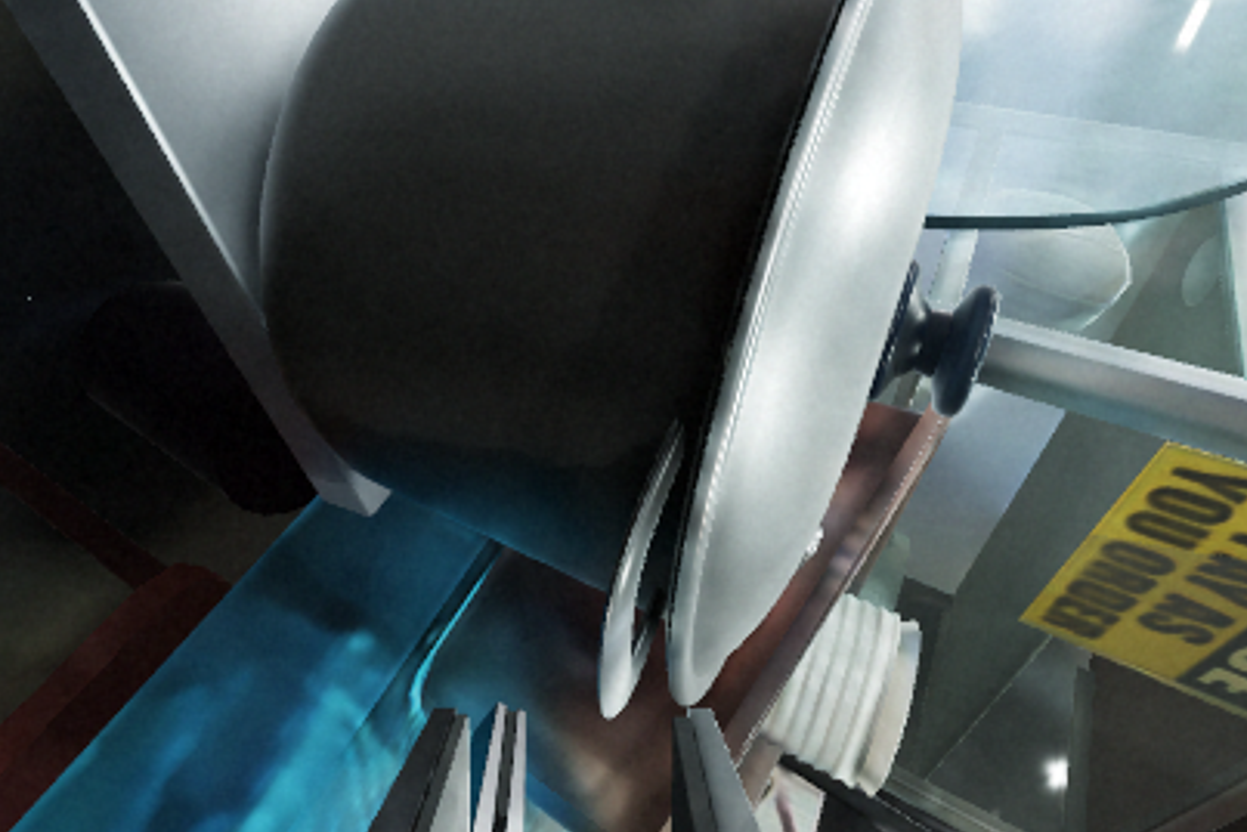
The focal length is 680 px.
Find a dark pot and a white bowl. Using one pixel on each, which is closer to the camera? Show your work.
Dark pot: at (484, 190), depth ≈ 20.1 cm
White bowl: at (886, 734), depth ≈ 55.4 cm
Compare the depths: 20.1 < 55.4
Closer to the camera: dark pot
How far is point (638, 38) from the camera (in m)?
0.194
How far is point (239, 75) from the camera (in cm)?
24.3
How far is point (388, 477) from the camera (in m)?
0.281
